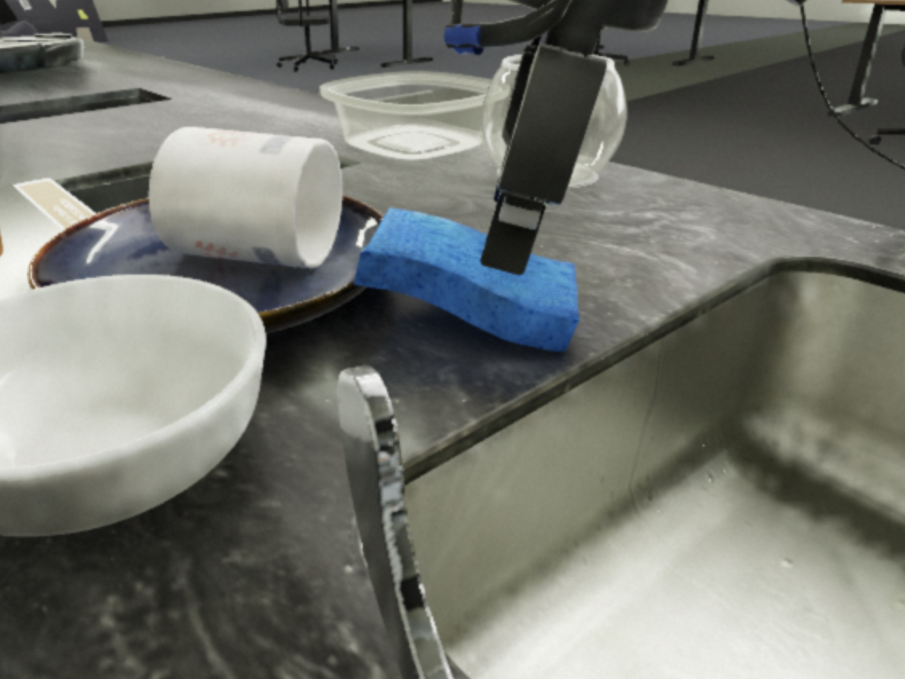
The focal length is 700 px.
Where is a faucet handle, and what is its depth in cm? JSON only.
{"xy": [371, 511], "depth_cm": 14.0}
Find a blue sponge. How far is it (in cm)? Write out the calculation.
Position in the image: (435, 275)
Endpoints: (370, 242), (578, 315)
Span in pixels = √((578 - 370)² + (315 - 242)²) = 220 px
Real span ≈ 11.2 cm
Depth = focal length × real span / span in pixels = 700 × 11.2 / 220 = 35.6 cm
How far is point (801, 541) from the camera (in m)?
0.43
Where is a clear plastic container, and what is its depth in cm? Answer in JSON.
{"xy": [373, 103], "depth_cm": 65.5}
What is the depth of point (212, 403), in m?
0.23
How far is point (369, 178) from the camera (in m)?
0.63
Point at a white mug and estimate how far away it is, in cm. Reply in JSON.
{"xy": [227, 180], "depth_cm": 40.3}
